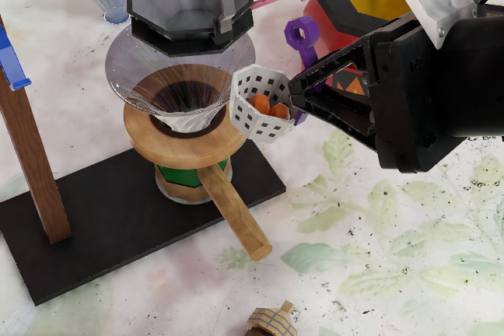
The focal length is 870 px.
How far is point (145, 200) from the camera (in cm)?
73.5
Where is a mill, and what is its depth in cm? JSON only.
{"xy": [224, 190], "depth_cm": 68.2}
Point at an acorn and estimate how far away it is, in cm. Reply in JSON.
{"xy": [274, 321], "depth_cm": 63.6}
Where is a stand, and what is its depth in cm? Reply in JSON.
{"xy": [139, 222], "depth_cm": 72.0}
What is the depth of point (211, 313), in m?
0.679
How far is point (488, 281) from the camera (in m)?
0.703
